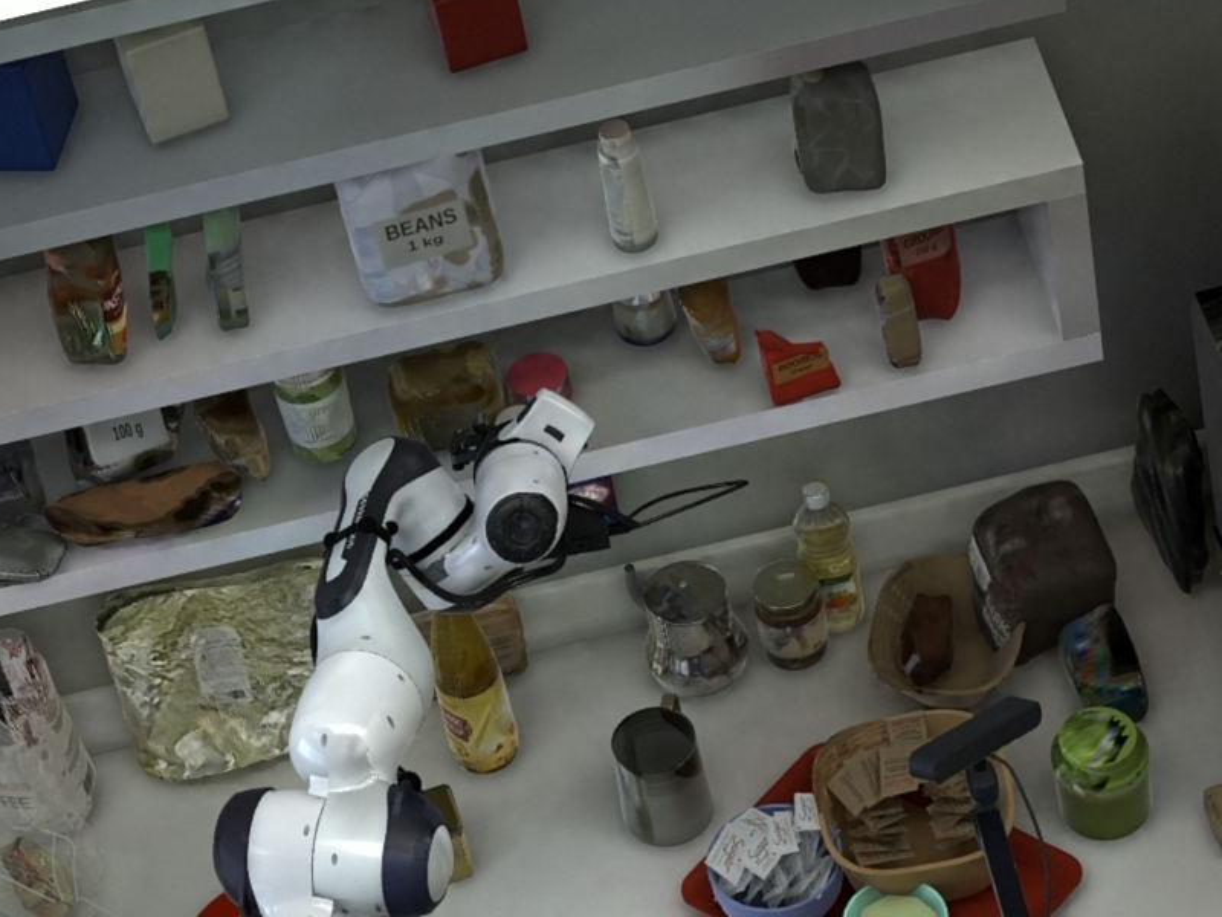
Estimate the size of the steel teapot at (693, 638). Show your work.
Actual span ~ 15.4 cm
Edge pixels: (673, 562), (709, 695)
Span in pixels = sqrt((709 - 673)**2 + (695 - 562)**2) = 138 px
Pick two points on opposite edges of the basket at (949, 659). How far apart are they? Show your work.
Actual span ~ 17.1 cm
Edge pixels: (873, 611), (1019, 647)
Span in pixels = sqrt((1019 - 873)**2 + (647 - 611)**2) = 150 px
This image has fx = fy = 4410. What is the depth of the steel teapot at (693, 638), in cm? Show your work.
Distance = focal length * actual span / span in pixels = 4410 * 15.4 / 138 = 492.1 cm
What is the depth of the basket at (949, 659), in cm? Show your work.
Distance = focal length * actual span / span in pixels = 4410 * 17.1 / 150 = 502.7 cm
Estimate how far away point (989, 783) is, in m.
4.243
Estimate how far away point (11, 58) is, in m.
4.094
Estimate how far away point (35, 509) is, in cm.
457.7
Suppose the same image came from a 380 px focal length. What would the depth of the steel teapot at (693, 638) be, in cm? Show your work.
Distance = focal length * actual span / span in pixels = 380 * 15.4 / 138 = 42.4 cm
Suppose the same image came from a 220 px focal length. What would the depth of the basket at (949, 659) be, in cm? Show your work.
Distance = focal length * actual span / span in pixels = 220 * 17.1 / 150 = 25.1 cm
